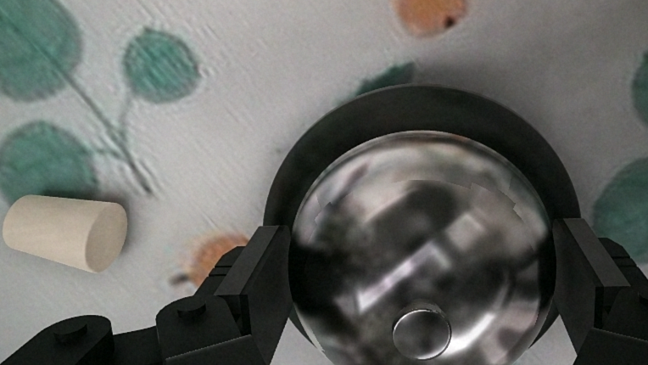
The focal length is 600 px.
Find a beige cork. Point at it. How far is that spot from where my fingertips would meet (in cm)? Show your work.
Where the fingertips would meet: pixel (421, 258), depth ≈ 15.1 cm
Beige cork: pixel (100, 240), depth ≈ 17.0 cm
Ahead = object depth - fingertip depth = 17.0 - 15.1 = 1.9 cm
Right of the fingertips ≈ -9.1 cm
Down from the fingertips ≈ -0.1 cm
Straight-line distance = √(ahead² + right² + down²) = √(1.9² + (-9.1)² + (-0.1)²) = 9.3 cm
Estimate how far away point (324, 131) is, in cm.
15.1
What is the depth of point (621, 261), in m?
0.131
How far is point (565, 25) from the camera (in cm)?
17.0
